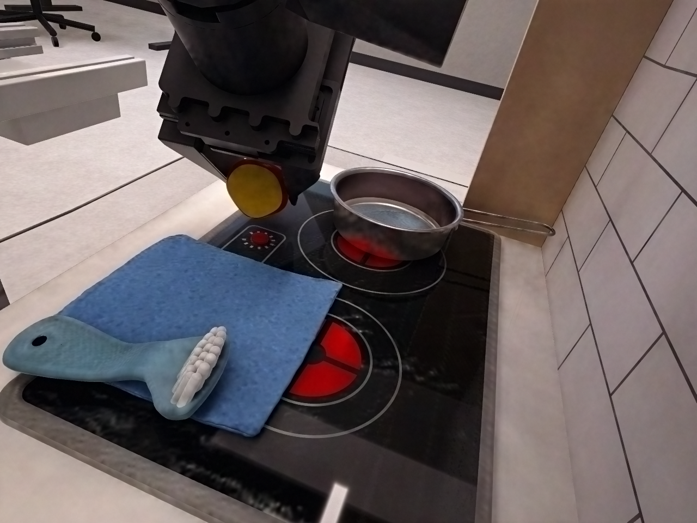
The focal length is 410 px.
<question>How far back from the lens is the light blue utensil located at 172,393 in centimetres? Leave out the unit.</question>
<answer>15.6</answer>
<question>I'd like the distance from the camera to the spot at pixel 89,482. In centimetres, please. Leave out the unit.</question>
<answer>14.5</answer>
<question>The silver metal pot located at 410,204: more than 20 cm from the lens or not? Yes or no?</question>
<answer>yes</answer>
